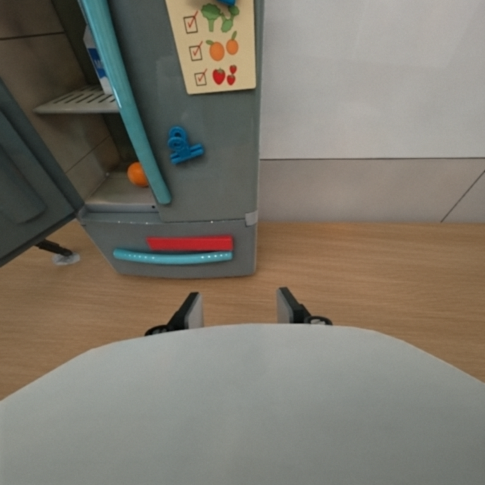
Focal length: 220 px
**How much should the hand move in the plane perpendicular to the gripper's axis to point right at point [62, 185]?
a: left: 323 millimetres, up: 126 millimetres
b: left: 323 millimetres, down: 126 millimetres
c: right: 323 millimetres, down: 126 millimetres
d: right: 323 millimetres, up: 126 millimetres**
a

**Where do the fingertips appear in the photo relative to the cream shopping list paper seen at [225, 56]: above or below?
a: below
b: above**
a

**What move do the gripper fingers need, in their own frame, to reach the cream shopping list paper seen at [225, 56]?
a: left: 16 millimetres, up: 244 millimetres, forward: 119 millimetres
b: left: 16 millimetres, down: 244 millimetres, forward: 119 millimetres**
a

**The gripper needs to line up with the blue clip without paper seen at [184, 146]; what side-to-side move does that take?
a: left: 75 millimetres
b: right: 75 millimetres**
a

